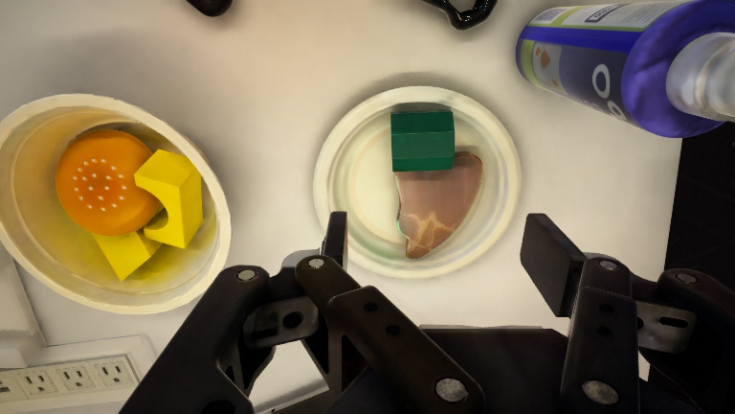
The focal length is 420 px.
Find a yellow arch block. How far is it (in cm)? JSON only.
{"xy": [162, 180], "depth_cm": 26.5}
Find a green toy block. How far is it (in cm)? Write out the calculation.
Position in the image: (418, 146)
Endpoints: (391, 141), (454, 139)
Size in pixels = √((454 - 391)² + (141 - 139)²) = 63 px
Physical size ≈ 3.9 cm
Distance from the camera = focal length × physical size / size in pixels = 420 × 3.9 / 63 = 26.0 cm
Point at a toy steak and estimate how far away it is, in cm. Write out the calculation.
Position in the image: (447, 195)
Endpoints: (396, 218), (478, 192)
Size in pixels = √((478 - 396)² + (218 - 192)²) = 86 px
Physical size ≈ 6.3 cm
Distance from the camera = focal length × physical size / size in pixels = 420 × 6.3 / 86 = 30.8 cm
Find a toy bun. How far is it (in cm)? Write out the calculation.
Position in the image: (108, 162)
Endpoints: (97, 130), (114, 236)
Size in pixels = √((114 - 97)² + (236 - 130)²) = 107 px
Physical size ≈ 7.3 cm
Distance from the camera = focal length × physical size / size in pixels = 420 × 7.3 / 107 = 28.7 cm
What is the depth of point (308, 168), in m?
0.32
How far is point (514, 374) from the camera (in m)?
0.08
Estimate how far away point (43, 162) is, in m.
0.28
